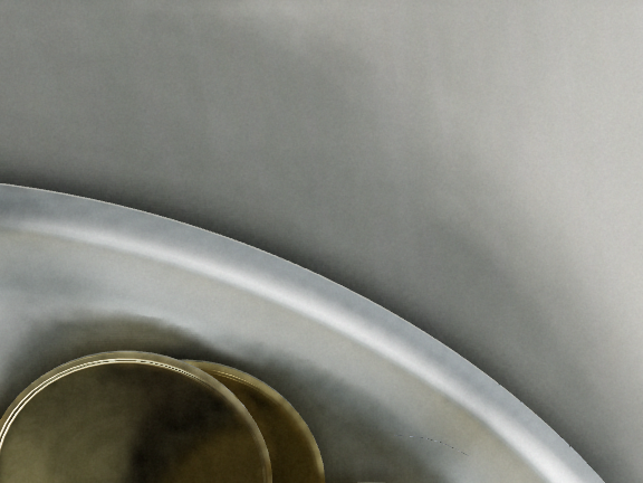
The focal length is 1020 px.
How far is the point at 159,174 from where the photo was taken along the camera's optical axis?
0.116m

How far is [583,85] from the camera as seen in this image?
4.54 inches

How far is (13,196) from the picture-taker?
0.097 meters

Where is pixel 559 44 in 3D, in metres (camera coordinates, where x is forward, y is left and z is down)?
(0.114, -0.026, -0.022)

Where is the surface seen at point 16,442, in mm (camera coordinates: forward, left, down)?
(118, 36, 23)

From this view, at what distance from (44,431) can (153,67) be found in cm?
4.4

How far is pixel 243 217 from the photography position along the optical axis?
11.8cm

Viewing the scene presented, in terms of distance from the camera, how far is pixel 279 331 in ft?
0.364

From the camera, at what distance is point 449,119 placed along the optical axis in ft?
0.380

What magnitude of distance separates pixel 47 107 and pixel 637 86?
66mm

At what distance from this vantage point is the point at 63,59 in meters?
0.111

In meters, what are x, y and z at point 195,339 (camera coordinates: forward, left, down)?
(0.119, 0.015, 0.011)

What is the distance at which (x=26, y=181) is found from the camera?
11.5 cm

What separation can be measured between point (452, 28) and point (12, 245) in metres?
0.053

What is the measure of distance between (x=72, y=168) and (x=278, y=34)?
2.8cm

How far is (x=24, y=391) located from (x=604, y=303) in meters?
0.069

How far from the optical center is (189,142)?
115mm

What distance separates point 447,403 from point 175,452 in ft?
0.110
